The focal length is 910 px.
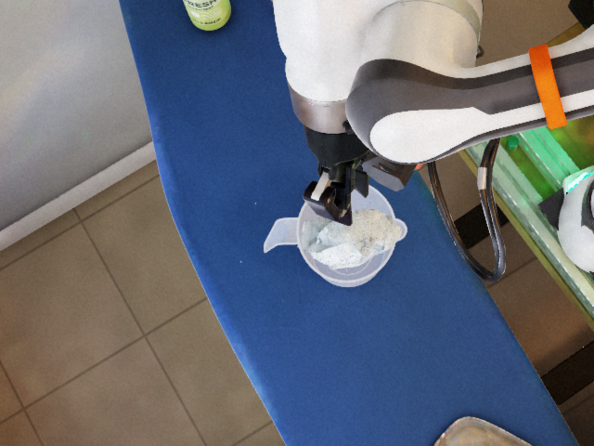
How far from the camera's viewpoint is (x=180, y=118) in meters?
1.338

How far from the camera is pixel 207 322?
2.167 metres

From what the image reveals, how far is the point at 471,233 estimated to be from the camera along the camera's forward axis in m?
2.060

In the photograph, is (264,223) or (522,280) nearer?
(264,223)

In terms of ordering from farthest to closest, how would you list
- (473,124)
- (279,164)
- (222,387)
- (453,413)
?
(222,387), (279,164), (453,413), (473,124)

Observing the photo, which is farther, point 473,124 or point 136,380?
point 136,380

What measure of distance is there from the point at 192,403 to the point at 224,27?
3.448 ft

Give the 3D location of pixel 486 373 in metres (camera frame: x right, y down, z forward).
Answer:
(0.257, 0.204, 1.231)

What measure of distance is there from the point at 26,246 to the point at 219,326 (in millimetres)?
525

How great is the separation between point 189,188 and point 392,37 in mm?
634

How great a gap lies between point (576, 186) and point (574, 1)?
0.337 meters

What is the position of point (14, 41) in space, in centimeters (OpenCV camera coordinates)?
(-47.8, -30.7, 153.7)

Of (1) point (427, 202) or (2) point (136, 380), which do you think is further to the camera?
(2) point (136, 380)

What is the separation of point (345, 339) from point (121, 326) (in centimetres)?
105.5

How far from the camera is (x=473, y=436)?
1206mm

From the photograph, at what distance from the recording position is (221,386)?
213.0cm

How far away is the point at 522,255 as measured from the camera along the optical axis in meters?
2.152

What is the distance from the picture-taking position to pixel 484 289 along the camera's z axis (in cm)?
125.7

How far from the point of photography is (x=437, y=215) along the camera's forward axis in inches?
50.32

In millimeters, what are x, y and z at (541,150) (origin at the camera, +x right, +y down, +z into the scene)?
(366, -109, 1359)

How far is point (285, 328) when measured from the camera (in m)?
1.256

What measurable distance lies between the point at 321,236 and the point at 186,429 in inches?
43.13

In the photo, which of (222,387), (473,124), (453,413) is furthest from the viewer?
(222,387)
